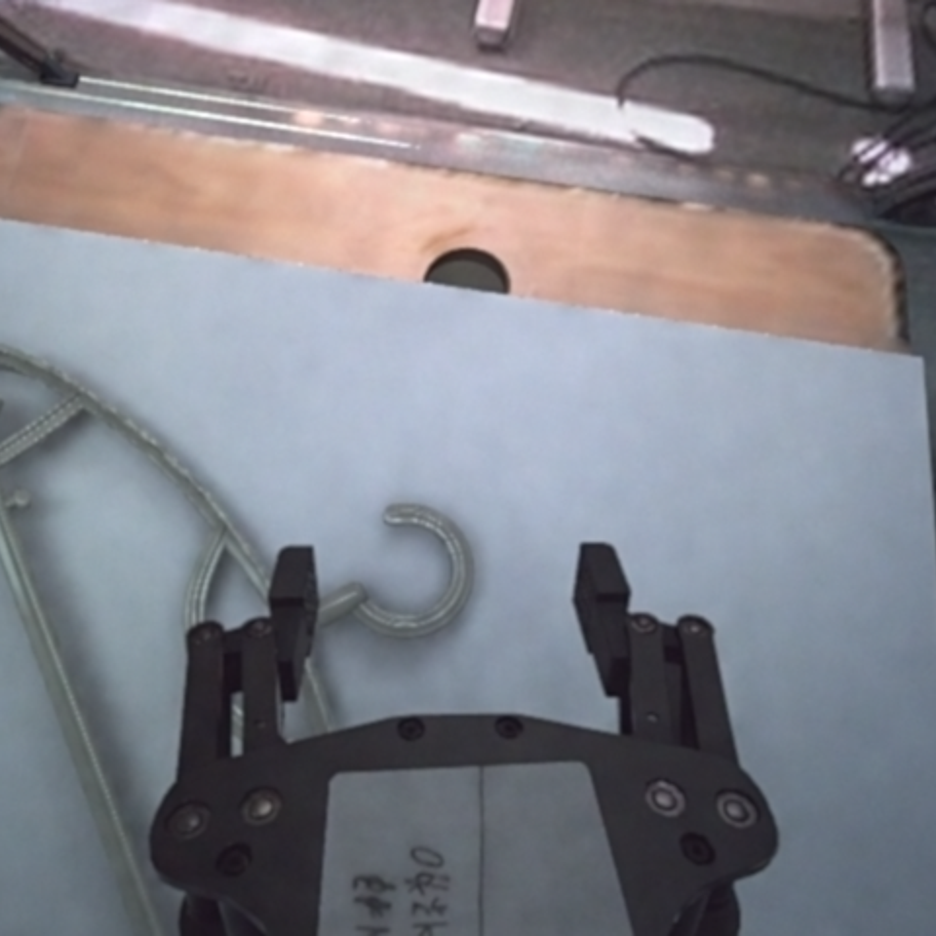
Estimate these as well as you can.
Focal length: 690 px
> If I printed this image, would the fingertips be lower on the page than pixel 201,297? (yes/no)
yes
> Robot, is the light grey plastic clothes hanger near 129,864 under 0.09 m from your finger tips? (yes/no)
no
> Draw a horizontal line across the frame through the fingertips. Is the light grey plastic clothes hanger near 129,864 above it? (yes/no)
no
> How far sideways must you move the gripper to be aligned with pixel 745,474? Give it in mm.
right by 156 mm
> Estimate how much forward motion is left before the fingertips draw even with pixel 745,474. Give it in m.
0.165 m
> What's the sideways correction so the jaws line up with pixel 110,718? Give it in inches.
left by 5.7 in
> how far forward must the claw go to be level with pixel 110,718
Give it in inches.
3.2 in
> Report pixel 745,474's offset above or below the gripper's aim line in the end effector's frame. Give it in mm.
down by 73 mm
